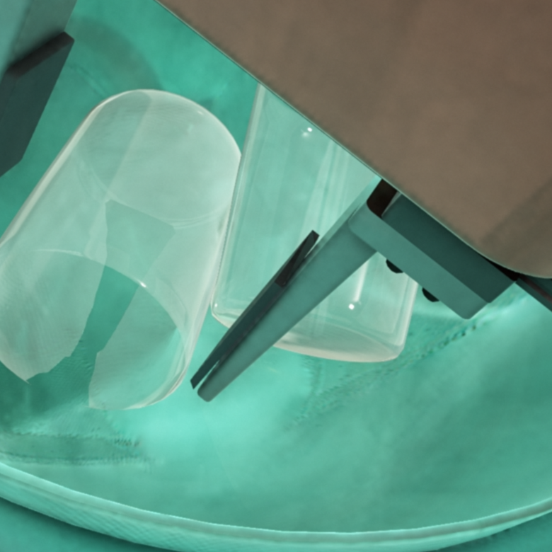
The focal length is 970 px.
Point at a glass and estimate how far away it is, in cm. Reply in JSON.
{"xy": [110, 182], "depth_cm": 23.2}
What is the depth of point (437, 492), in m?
0.211
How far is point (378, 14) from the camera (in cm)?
14.0
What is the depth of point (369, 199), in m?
0.167
